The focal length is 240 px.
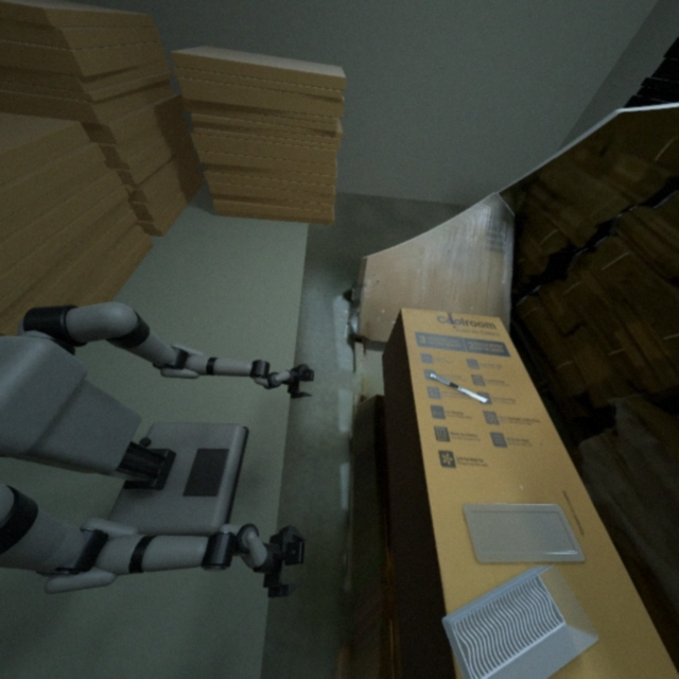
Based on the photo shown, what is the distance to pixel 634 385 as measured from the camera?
119.9 cm

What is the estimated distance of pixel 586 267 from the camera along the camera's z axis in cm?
145.9

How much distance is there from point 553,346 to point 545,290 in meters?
0.422

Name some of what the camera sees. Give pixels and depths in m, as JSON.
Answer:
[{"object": "clear plastic tray lid", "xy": [515, 530], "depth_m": 0.606}, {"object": "large cardboard carton", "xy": [429, 418], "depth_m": 0.770}, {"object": "white wavy ribbed panel", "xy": [535, 643], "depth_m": 0.486}]

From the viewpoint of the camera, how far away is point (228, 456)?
1178mm

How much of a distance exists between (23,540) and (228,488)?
82.8 centimetres

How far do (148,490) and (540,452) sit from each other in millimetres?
1544

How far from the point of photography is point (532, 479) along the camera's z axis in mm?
690

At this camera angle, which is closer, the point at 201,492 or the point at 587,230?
the point at 201,492

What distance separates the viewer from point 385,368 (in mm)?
1257

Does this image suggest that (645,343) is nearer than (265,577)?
No

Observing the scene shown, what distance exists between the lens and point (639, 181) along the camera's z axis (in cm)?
123.7

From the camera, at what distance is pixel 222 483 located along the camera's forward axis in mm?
1110

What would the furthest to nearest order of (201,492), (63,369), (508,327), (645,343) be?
(508,327), (645,343), (201,492), (63,369)

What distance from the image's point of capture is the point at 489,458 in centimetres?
71.2

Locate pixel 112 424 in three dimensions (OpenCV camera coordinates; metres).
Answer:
(-0.615, 0.232, 0.645)

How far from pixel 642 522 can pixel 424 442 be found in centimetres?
121.7

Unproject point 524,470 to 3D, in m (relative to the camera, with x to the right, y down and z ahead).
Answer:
(0.547, 0.387, 0.702)
